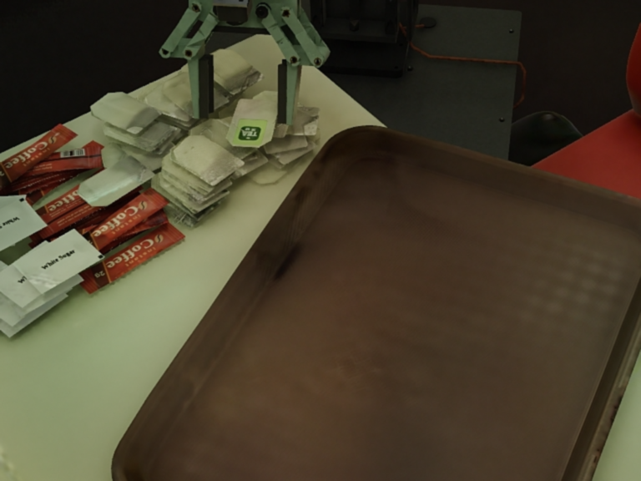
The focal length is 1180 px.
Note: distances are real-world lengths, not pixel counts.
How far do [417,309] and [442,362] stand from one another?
0.178ft

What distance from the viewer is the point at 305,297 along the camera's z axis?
928 mm

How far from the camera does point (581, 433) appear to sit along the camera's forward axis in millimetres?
824

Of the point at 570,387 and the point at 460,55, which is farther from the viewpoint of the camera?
the point at 460,55

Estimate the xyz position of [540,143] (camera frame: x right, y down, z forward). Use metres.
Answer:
(0.396, -0.175, 2.123)

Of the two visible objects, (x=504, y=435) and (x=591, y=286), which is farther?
(x=591, y=286)

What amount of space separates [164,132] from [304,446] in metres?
0.329

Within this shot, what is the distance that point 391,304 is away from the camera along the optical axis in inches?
36.21

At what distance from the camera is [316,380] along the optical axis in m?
0.872

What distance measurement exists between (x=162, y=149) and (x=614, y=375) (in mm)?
425

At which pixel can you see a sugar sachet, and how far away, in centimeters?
[68, 254], 92.7 centimeters

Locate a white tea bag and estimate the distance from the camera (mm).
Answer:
[257, 127], 1015 mm

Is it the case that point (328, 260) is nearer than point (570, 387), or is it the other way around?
point (570, 387)

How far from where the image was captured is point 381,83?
6.211 feet

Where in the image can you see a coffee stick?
[164, 240]

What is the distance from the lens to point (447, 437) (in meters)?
0.833

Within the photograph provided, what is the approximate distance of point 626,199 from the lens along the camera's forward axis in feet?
3.159

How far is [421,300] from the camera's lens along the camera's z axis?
92.1 centimetres

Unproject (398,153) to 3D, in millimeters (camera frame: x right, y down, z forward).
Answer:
(68, -76, 1029)

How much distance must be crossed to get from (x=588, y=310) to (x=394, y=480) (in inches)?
8.46
